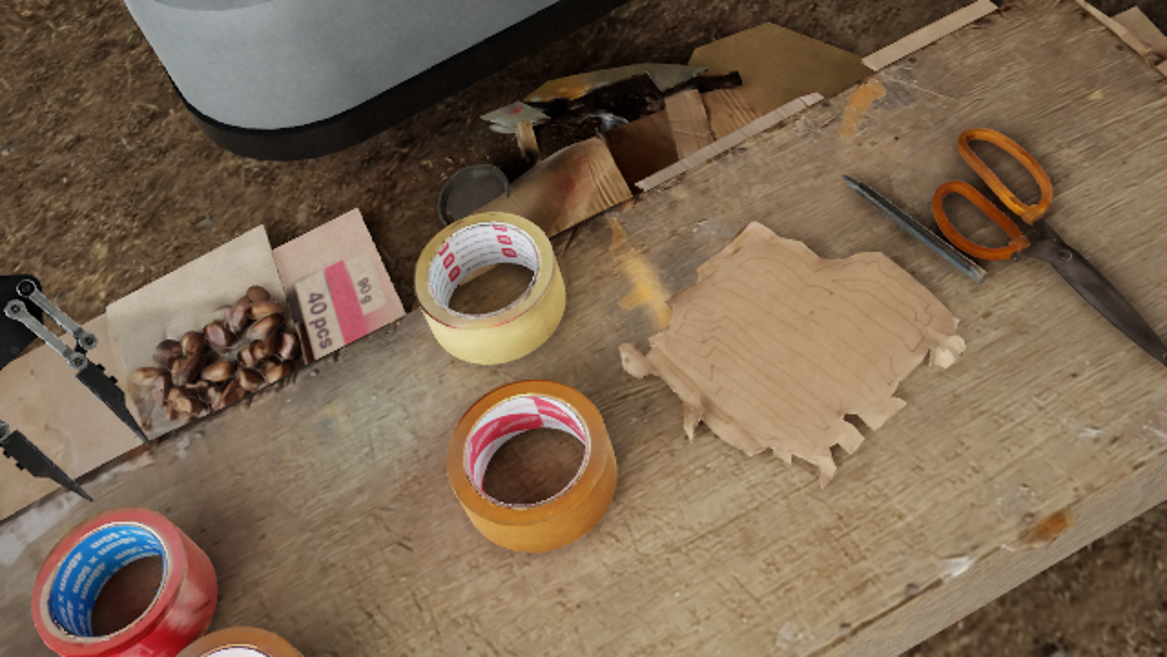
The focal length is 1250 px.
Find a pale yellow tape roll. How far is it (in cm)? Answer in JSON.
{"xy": [529, 249], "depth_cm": 89.0}
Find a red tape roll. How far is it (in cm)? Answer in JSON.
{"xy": [77, 579], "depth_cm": 81.4}
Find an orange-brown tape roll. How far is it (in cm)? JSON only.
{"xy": [595, 493], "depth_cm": 77.7}
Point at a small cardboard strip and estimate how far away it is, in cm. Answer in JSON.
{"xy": [688, 135], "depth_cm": 132.1}
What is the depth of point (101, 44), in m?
1.57
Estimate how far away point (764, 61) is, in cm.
136.7
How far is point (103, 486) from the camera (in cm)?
88.4
